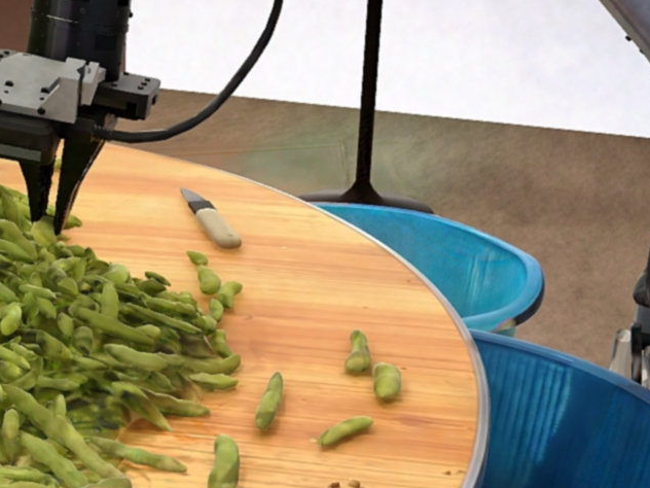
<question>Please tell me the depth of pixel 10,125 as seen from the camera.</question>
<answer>74.9 cm</answer>
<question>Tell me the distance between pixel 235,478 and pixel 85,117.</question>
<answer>24.4 cm</answer>
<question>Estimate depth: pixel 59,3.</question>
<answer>80.0 cm</answer>
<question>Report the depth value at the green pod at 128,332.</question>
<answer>77.0 cm</answer>
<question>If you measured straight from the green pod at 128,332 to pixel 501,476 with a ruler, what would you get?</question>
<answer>35.5 cm</answer>
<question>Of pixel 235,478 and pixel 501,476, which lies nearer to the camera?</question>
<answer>pixel 235,478</answer>
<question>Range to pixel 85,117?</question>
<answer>81.0 cm</answer>
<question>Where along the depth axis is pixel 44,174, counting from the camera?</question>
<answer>84.4 cm</answer>
